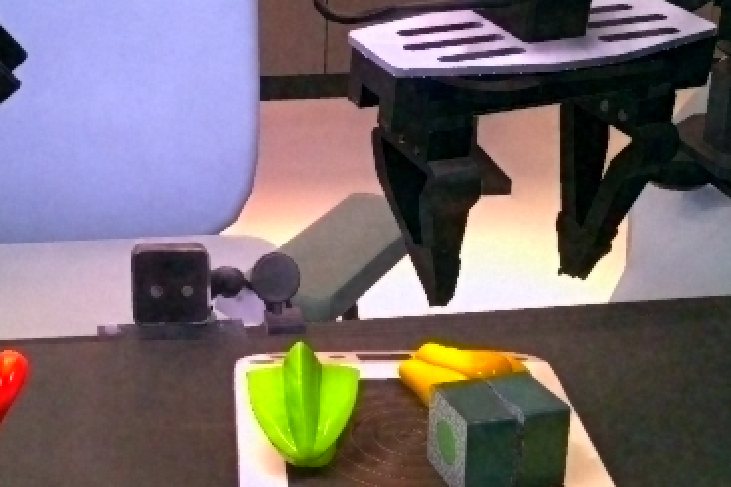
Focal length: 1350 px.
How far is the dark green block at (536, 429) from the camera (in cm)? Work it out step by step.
Real size ~ 4.9 cm
Endpoints: (521, 371), (551, 486)
Size in the image = sqrt((551 - 521)**2 + (486 - 371)**2) = 119 px
Depth = focal length * real size / size in the image = 1350 * 4.9 / 119 = 55.6 cm
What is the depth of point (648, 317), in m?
0.778
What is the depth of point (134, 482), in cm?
62.8
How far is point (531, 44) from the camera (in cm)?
51.7
